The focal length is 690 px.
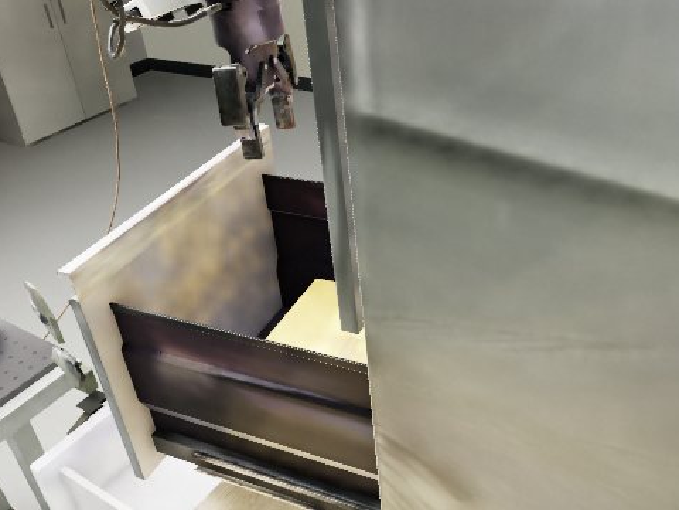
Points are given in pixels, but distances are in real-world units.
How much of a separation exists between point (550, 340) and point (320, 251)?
1.822ft

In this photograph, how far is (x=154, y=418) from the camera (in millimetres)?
818

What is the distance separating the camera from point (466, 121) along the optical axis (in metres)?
0.407

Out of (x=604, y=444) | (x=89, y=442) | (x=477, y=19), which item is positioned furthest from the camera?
(x=89, y=442)

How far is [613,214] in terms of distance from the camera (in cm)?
39.7

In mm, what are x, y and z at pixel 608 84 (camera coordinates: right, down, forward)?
(142, -90, 360)

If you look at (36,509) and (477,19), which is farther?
(36,509)

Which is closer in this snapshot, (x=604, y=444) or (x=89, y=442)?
(x=604, y=444)

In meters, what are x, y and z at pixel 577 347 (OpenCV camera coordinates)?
(0.160, 0.062, 0.457)

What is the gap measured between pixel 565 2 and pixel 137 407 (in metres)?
0.639

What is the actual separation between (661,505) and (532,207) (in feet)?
0.837

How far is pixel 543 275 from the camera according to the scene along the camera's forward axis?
439 mm

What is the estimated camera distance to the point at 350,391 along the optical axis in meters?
0.633

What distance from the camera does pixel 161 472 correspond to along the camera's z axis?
3.534 feet

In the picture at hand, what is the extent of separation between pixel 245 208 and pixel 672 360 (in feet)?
2.021

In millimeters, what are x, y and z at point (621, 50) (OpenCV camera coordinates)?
(144, -105, 349)

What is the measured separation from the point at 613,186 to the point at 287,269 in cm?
68.1

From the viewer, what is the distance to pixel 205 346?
2.270ft

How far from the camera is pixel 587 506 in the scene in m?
0.531

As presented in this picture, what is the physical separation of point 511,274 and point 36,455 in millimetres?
1219

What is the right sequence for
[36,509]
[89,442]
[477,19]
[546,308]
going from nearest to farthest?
[477,19] → [546,308] → [89,442] → [36,509]

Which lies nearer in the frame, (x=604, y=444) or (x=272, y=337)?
(x=604, y=444)

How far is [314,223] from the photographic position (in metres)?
0.965
